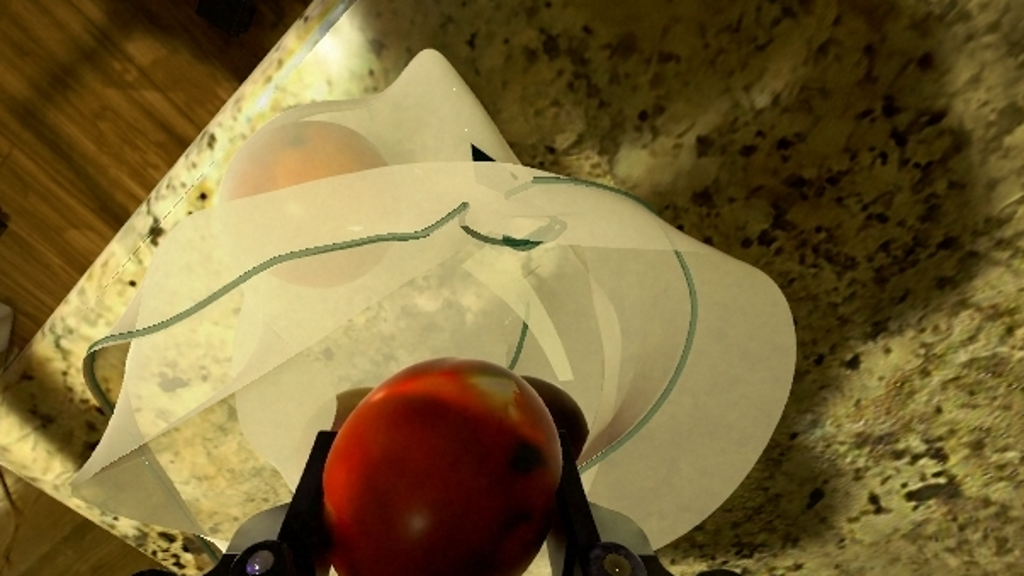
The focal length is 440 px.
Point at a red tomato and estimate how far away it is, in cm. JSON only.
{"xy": [474, 480], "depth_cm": 9.4}
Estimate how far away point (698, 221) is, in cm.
21.5
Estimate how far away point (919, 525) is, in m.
0.29
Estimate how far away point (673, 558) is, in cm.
31.1
